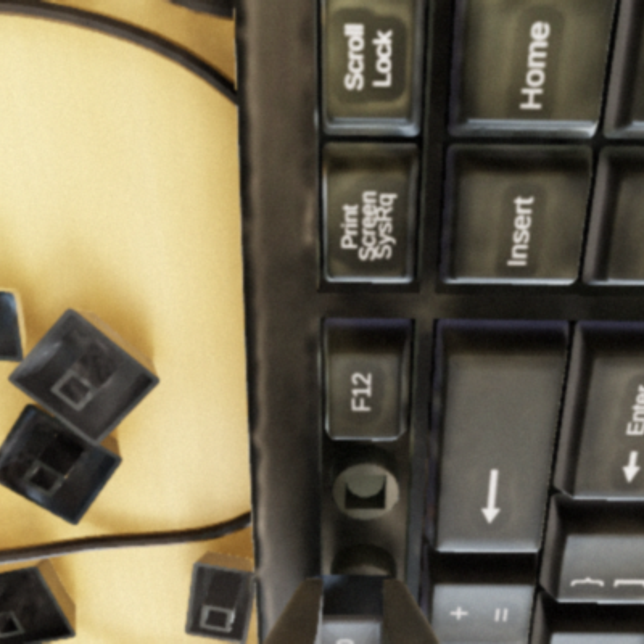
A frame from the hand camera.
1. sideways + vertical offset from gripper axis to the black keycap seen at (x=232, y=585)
left 0.023 metres, then down 0.014 metres
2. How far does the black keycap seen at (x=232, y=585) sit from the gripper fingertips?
0.033 metres
